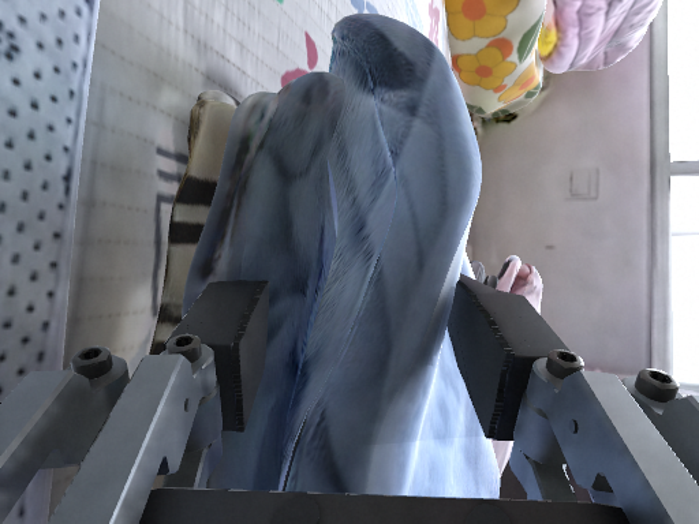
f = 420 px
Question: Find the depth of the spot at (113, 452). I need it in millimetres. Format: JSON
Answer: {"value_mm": 42}

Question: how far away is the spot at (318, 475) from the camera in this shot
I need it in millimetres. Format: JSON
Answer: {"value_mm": 80}

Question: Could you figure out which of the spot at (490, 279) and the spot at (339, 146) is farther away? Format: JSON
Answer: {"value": "spot at (490, 279)"}

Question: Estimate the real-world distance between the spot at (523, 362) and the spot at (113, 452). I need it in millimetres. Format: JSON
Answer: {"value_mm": 65}

